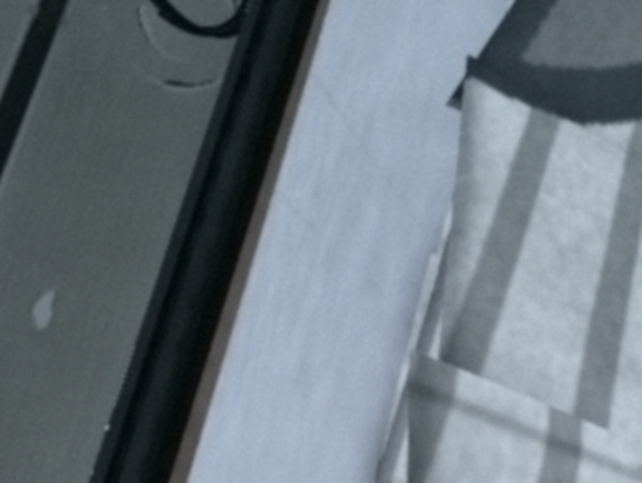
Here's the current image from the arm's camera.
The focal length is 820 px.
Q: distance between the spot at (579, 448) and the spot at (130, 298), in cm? 124.8
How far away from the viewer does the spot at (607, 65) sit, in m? 0.200
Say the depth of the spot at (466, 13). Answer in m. 0.326
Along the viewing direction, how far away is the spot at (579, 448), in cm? 13.1
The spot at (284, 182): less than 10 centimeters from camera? no
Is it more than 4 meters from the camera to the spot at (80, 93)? no
